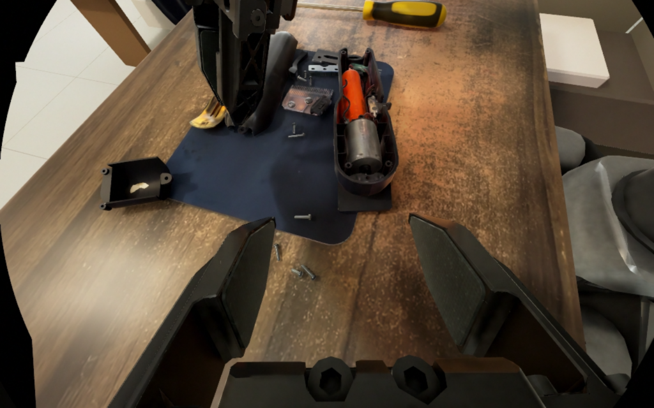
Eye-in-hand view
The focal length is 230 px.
how far is it the black housing near x=362, y=177 to the grey cutter blade near x=331, y=54
Round it.
19 centimetres.
Estimate depth: the point at x=197, y=140. Round it.
22 centimetres.
is the camera less than 9.2 centimetres away from the black motor cover near x=135, y=173
Answer yes or no.
No.
Please tell me the depth of the grey cutter blade near x=331, y=54 as seen from the camera. Round it.
27 centimetres.
Estimate depth: the black housing near x=362, y=177. Round it.
17 centimetres.
I want to know how far the point at x=106, y=27 is from the camera. Round it.
127 centimetres.
What depth would a depth sensor at the camera report for the point at x=384, y=96? Round it.
24 centimetres.
Tell me the distance between the camera and the silver toothed blade near x=301, y=94. Round it.
24 centimetres.
